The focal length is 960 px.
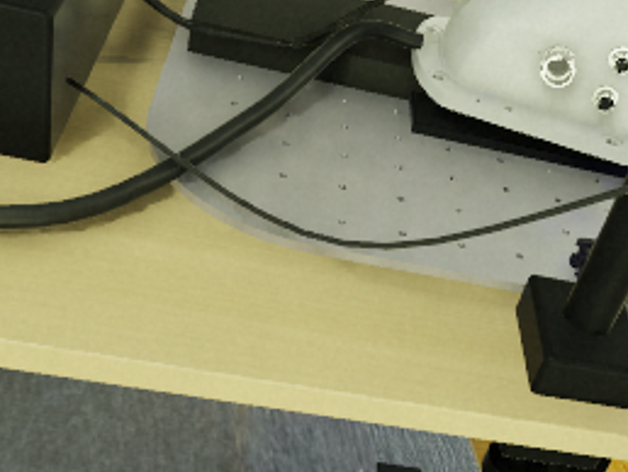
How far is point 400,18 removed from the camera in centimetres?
78.5

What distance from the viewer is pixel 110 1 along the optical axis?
27.86 inches

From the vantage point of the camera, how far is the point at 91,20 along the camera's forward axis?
645 millimetres

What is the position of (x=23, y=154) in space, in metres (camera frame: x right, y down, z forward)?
(-0.164, -0.045, 0.580)

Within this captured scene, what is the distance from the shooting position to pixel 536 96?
68.0 centimetres

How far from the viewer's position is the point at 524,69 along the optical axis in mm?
672

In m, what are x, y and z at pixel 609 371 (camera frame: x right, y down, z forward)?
(0.158, 0.072, 0.493)

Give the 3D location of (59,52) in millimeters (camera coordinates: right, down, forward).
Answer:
(-138, -100, 564)

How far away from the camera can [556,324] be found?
512mm

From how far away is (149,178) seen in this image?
1.852 feet

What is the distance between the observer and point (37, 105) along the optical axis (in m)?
0.56

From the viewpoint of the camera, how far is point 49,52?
54.4 cm
